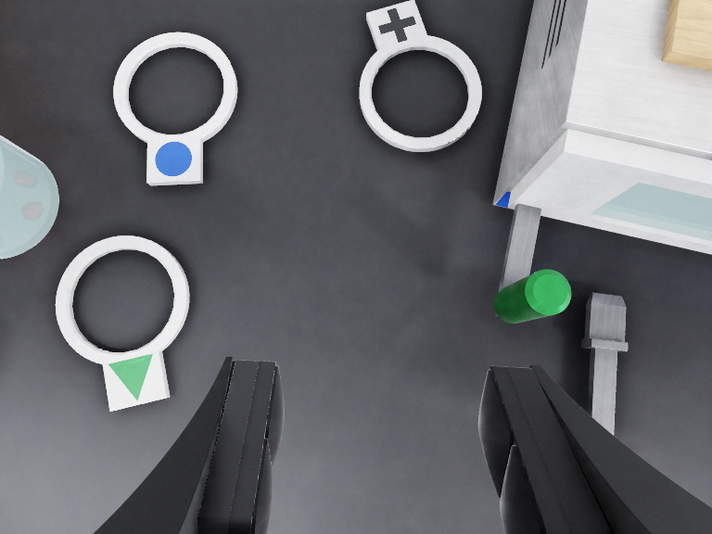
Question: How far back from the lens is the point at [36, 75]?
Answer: Somewhere near 275mm.

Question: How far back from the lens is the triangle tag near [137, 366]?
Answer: Somewhere near 244mm.

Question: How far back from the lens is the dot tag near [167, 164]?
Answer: Somewhere near 261mm.

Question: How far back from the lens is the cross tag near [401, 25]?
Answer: Somewhere near 273mm.

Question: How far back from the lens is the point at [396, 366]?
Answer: Somewhere near 250mm.

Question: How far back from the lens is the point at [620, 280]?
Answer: Somewhere near 256mm.

